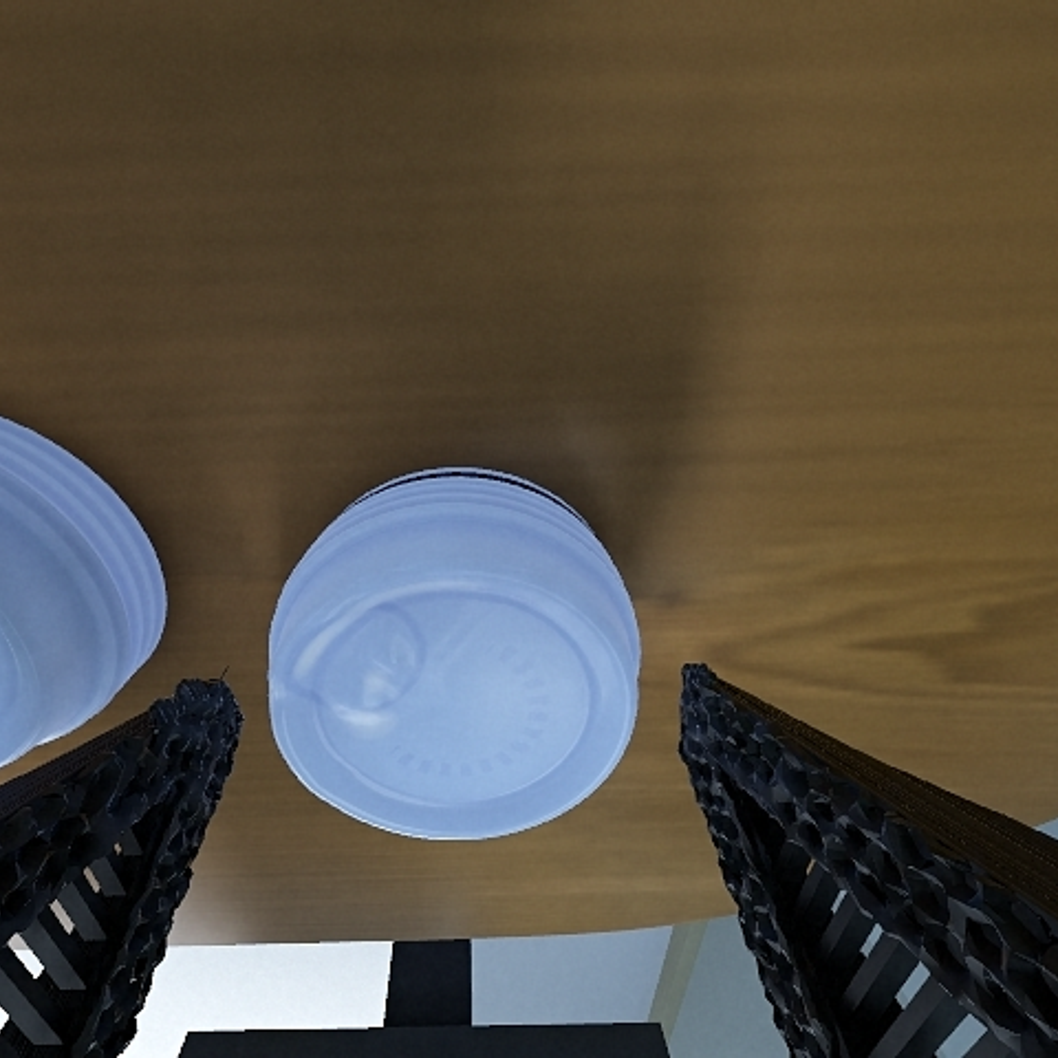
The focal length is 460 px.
**Question:** How far is the white lid at x=503, y=666 from me, looking through this camera, in millimetres?
**Answer:** 88 mm

**Question:** What gripper opening do I need for the white lid at x=503, y=666, in millimetres?
**Answer:** 66 mm

